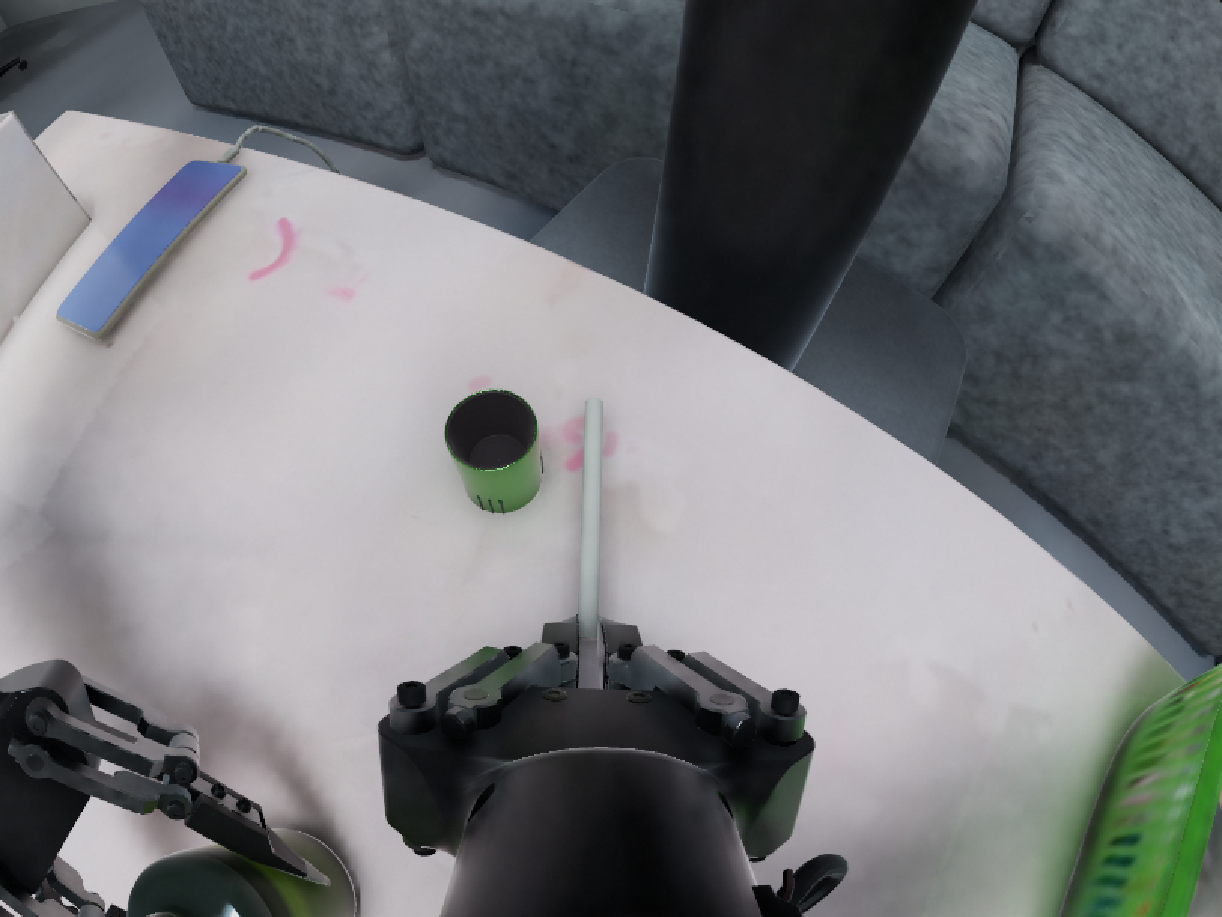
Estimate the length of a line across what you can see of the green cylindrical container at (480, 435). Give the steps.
Real span ≈ 3.3 cm
Edge pixels: (456, 467), (538, 434)
Apparent span = sqrt((538 - 456)^2 + (467 - 434)^2) = 88 px
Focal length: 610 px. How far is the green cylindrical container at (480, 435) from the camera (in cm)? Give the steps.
Depth = focal length * real span / apparent span = 610 * 3.3 / 88 = 22.9 cm
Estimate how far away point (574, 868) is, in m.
0.06
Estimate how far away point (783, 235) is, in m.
0.27
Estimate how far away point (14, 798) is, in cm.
11.6
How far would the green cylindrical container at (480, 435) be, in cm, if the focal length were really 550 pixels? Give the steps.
Depth = focal length * real span / apparent span = 550 * 3.3 / 88 = 20.6 cm
